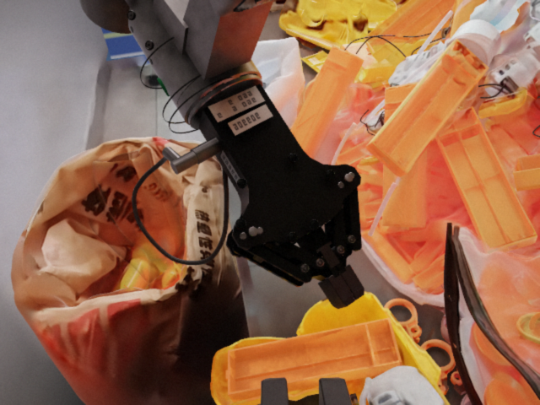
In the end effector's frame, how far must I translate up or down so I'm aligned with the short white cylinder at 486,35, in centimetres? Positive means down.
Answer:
-10.8
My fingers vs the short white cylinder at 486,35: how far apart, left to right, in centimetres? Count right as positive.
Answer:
15.6
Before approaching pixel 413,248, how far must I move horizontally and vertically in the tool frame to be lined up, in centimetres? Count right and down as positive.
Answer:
10.9, 5.1
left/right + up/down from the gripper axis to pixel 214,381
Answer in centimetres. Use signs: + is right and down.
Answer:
-4.3, 10.8
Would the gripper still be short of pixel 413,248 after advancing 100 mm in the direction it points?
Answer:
Yes.
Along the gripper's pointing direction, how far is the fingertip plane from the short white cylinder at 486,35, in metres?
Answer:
0.252
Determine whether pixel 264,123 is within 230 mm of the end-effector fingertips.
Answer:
Yes.
